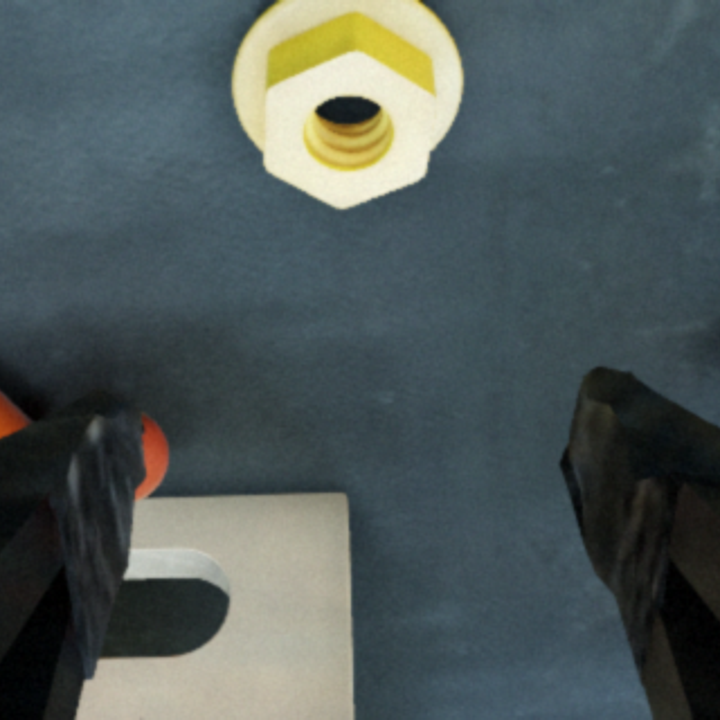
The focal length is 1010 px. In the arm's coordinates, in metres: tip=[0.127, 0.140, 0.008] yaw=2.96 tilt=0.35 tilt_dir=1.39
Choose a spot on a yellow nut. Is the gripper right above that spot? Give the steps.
Yellow nut: pixel (399, 41)
Where the gripper would land: (347, 203)
Error right in the picture ≈ 0.007 m
Error up in the picture ≈ 0.022 m
Picture right, in the arm's axes = (cos(yaw), sin(yaw)) = (cos(2.96), sin(2.96)) = (-0.984, 0.181)
Picture up, in the arm's axes = (-sin(yaw), cos(yaw)) = (-0.181, -0.984)
Move = error right × picture right + error up × picture up = 0.007 × (-0.984, 0.181) + 0.022 × (-0.181, -0.984) = (-0.011, -0.020) m
Target = tip + move = (0.127, 0.140) + (-0.011, -0.020) = (0.116, 0.120) m
Length of the move = √((-0.011)² + (-0.020)²) = 0.023 m
Lined up (within 0.02 m)? 0.023 ≥ 0.02, so no
